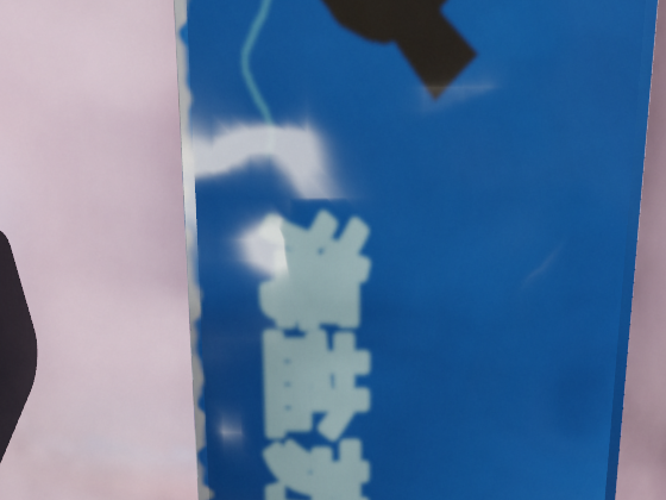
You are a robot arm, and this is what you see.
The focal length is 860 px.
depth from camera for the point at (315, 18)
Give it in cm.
7.8
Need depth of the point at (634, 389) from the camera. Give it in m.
0.146
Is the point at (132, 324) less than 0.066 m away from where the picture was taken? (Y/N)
N
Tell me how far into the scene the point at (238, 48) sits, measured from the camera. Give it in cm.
7.9
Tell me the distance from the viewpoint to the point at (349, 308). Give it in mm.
86
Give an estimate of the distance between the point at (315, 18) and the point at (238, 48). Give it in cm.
0.8
